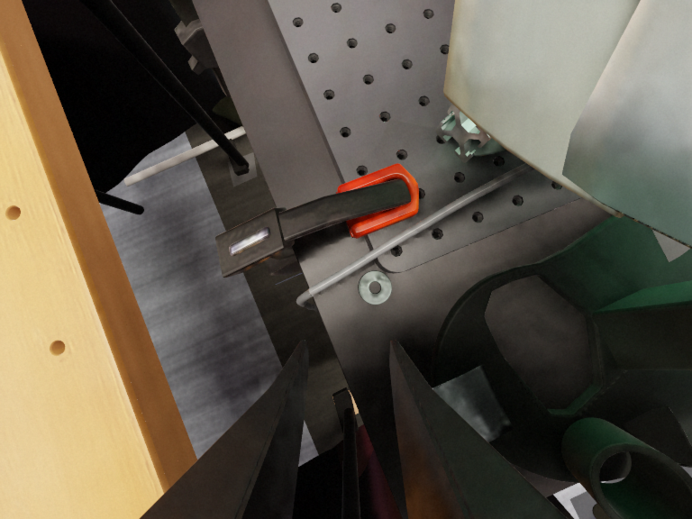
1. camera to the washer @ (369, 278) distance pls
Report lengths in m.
0.146 m
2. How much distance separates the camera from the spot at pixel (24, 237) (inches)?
5.4 in
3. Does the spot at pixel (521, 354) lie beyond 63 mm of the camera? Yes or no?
Yes
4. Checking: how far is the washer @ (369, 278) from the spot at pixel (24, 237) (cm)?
19.5 cm
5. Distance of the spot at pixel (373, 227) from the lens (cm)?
13.0 cm
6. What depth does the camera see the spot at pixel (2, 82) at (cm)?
14.4 cm
